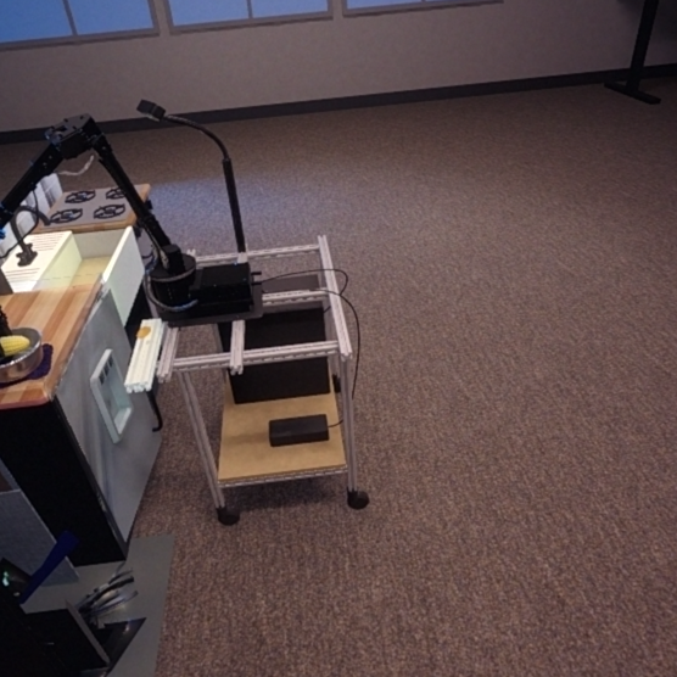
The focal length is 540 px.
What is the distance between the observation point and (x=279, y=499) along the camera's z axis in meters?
1.35

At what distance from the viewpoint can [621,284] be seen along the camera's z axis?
204.5cm

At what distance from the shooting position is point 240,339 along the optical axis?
101.6 cm

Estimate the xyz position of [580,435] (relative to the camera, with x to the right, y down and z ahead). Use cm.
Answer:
(63.5, 25.4, 146.7)

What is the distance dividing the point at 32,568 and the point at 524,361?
141.6 centimetres

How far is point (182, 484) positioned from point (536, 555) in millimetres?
856

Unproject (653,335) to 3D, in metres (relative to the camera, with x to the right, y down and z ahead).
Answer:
(1.012, -0.012, 1.790)

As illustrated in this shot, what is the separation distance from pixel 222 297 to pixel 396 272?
1269 mm

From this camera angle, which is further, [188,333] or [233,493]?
[188,333]

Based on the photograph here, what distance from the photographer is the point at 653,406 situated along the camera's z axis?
1538 millimetres

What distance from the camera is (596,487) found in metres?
1.33

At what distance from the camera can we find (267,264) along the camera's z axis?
2.33 meters

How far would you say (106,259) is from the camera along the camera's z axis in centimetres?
149.7

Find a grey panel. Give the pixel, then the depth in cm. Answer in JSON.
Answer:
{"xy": [84, 399], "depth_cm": 107.0}

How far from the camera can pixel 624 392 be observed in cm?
158.6

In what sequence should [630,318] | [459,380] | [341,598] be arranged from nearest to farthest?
[341,598] → [459,380] → [630,318]

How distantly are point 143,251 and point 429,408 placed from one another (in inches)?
38.19

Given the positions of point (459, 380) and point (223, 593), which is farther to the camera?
point (459, 380)

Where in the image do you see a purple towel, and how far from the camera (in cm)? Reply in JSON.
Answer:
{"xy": [38, 371], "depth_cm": 94.2}
